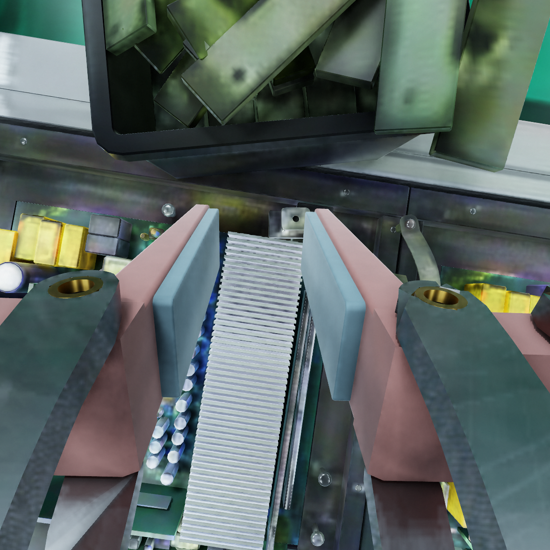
Input: What distance separates the long green bar near (282, 15) from the camera? Measure in cm. Just the number.
Output: 13.0
Input: Point (538, 51) and point (54, 146): which of them is farther from the lens?
Output: point (54, 146)
Input: Relative to the camera, is point (468, 249) nearer than point (261, 345)?
Output: No.
Input: How far do you reckon point (468, 249) is from the long green bar near (282, 15)? Measure in cm. Just the number.
Output: 19.7
Input: Answer this for the image: point (246, 420) closer to the camera than point (324, 394)?
Output: Yes.
Input: Find the distance between point (30, 154) and the camera. Measure in cm. Just the number.
Output: 22.3
